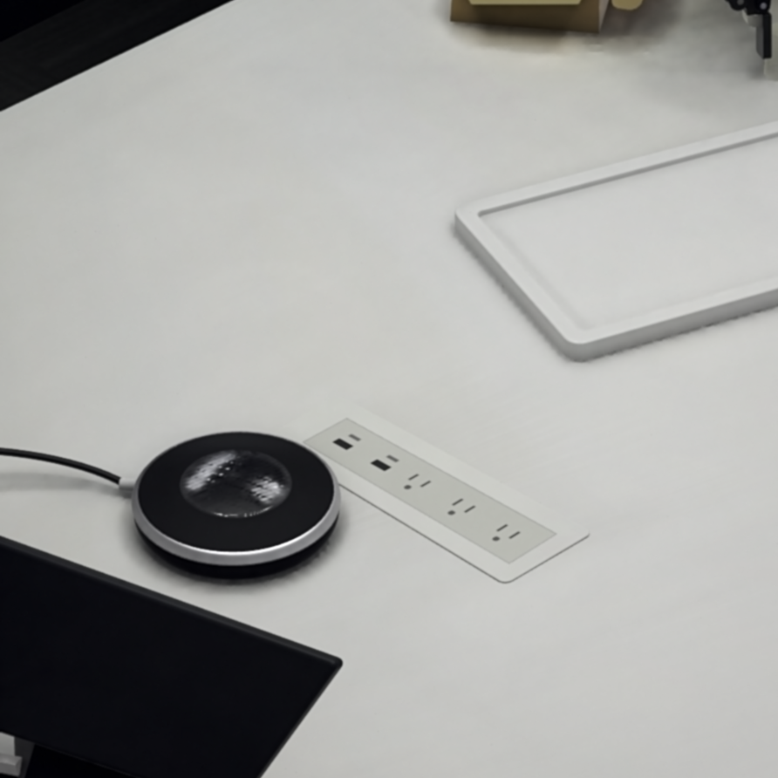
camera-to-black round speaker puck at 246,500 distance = 8 feet
